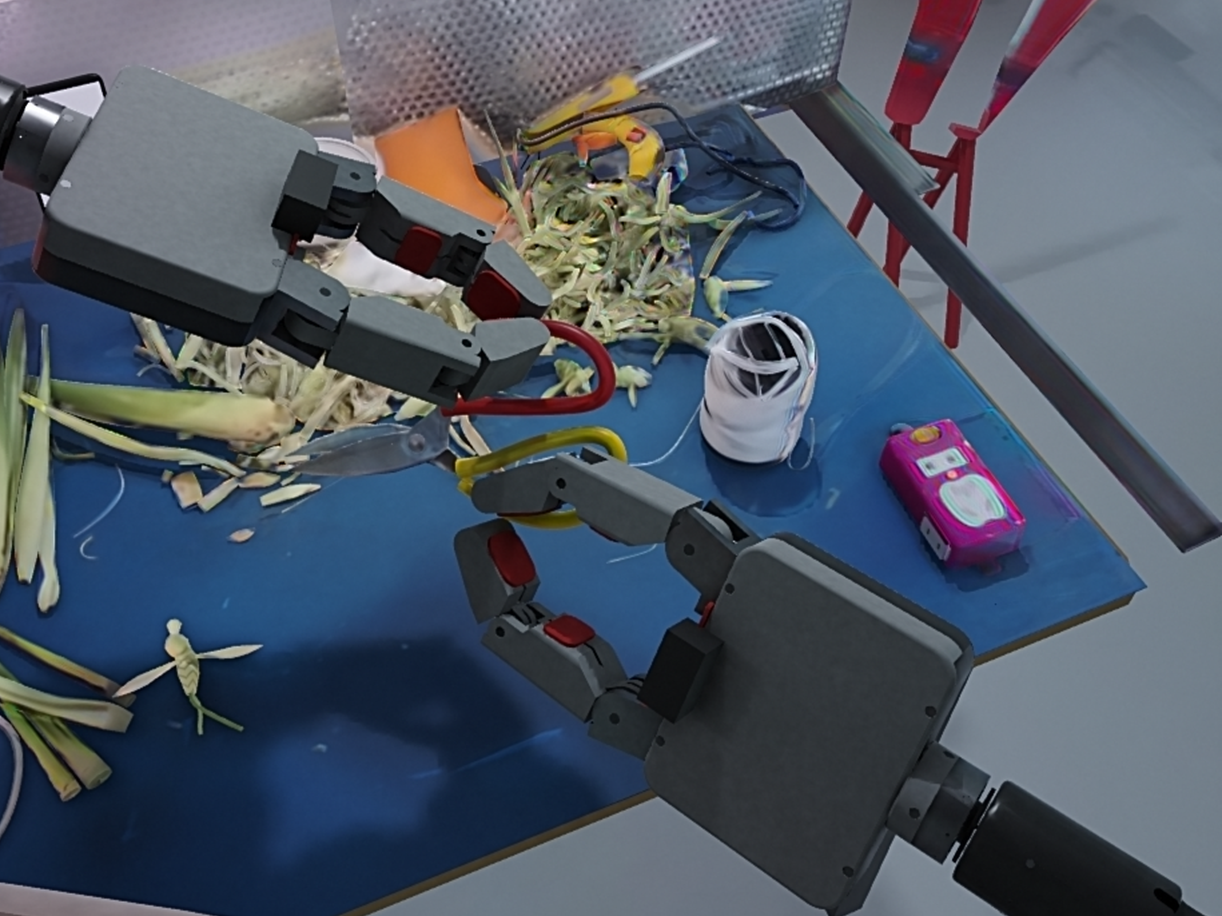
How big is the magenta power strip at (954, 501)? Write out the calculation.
Actual span: about 11.6 cm
Endpoints: (897, 424), (995, 556)
Span in pixels = sqrt((995 - 897)^2 + (556 - 424)^2) = 164 px
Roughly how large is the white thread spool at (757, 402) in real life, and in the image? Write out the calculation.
Actual span: about 11.4 cm
Endpoints: (752, 469), (765, 311)
Span in pixels = sqrt((765 - 752)^2 + (469 - 311)^2) = 159 px
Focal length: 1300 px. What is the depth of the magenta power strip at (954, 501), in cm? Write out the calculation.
Distance from the camera = focal length * actual span / span in pixels = 1300 * 11.6 / 164 = 92.0 cm
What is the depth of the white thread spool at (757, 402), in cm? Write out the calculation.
Distance from the camera = focal length * actual span / span in pixels = 1300 * 11.4 / 159 = 93.2 cm
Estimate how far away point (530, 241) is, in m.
1.056
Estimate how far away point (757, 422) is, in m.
0.890
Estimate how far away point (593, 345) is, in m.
0.709
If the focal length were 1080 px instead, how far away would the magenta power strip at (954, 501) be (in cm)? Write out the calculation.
Distance from the camera = focal length * actual span / span in pixels = 1080 * 11.6 / 164 = 76.4 cm
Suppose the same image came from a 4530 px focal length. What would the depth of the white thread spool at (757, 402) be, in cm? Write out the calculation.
Distance from the camera = focal length * actual span / span in pixels = 4530 * 11.4 / 159 = 324.8 cm
